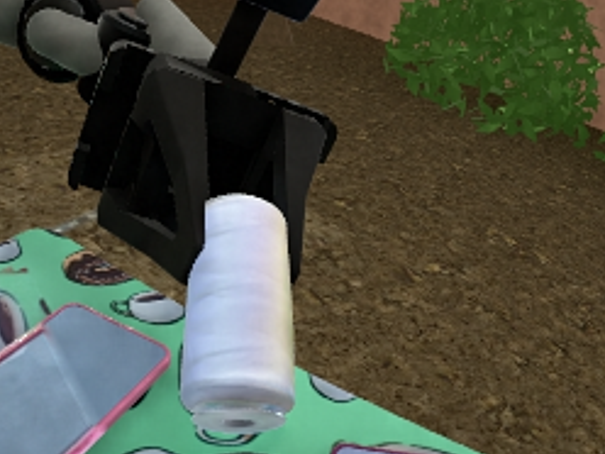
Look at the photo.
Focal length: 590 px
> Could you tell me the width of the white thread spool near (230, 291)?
It measures about 1.1 inches.
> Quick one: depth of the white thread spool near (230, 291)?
5.8 inches, roughly.
